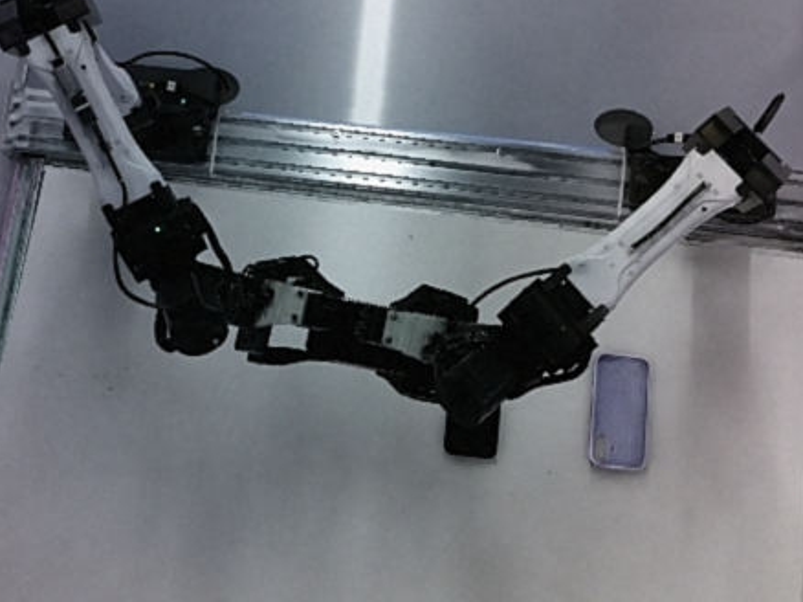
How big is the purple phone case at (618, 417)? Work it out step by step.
Actual size ~ 15.2 cm
Edge pixels: (616, 467), (622, 354)
Size in pixels = sqrt((622 - 616)**2 + (467 - 354)**2) = 113 px
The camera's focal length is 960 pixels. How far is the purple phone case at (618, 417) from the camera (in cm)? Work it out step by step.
Distance = focal length * actual size / size in pixels = 960 * 15.2 / 113 = 129.1 cm
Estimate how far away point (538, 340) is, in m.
0.908
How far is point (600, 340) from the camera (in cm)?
131.8
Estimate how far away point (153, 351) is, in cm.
131.7
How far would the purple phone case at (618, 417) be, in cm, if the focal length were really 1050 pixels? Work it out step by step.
Distance = focal length * actual size / size in pixels = 1050 * 15.2 / 113 = 141.2 cm
